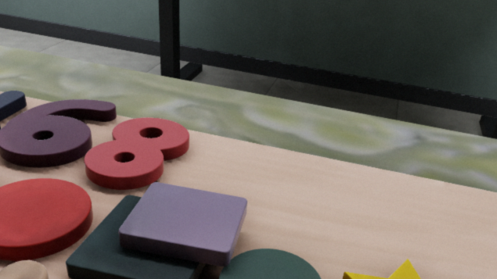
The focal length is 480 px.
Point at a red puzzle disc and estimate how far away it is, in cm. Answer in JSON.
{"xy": [45, 209], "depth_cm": 16.0}
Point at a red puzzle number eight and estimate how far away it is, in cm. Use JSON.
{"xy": [144, 140], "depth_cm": 20.4}
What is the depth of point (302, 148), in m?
0.24
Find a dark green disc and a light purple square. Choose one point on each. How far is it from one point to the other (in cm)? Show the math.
Dark green disc: at (268, 278), depth ≈ 14.1 cm
Light purple square: at (162, 218), depth ≈ 15.1 cm
Gap across the image ≈ 3.7 cm
Depth gap = 15.1 − 14.1 = 1.0 cm
Distance = √(gap across the image² + depth gap²) = √(3.7² + 1.0²) = 3.8 cm
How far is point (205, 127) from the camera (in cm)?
25.4
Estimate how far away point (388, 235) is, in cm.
17.3
